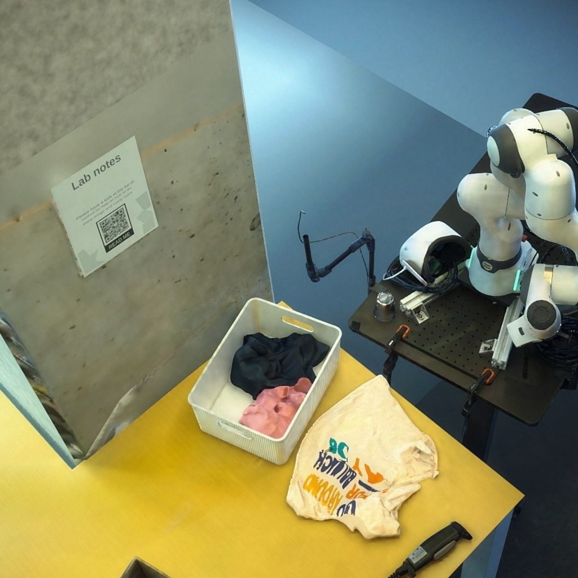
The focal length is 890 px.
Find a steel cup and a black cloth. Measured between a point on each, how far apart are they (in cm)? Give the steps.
Steel cup: pixel (384, 299), depth ≈ 252.9 cm
Black cloth: pixel (259, 350), depth ≈ 248.5 cm
Difference in the image plane ≈ 38.3 cm
Depth difference = 252.9 − 248.5 = 4.4 cm
Total distance = √(difference in the image plane² + depth difference²) = √(38.3² + 4.4²) = 38.6 cm
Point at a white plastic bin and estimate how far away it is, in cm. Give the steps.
Position in the image: (217, 394)
Opposite edges: (230, 443), (300, 313)
Apparent size = √((300 − 230)² + (443 − 313)²) = 148 px
Actual size ≈ 40.8 cm
Distance from the camera = focal length × actual size / apparent size = 890 × 40.8 / 148 = 245.4 cm
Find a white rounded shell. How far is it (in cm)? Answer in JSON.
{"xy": [437, 236], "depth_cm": 254.1}
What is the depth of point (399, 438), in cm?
239.2
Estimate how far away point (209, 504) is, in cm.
232.1
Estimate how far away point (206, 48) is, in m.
1.885
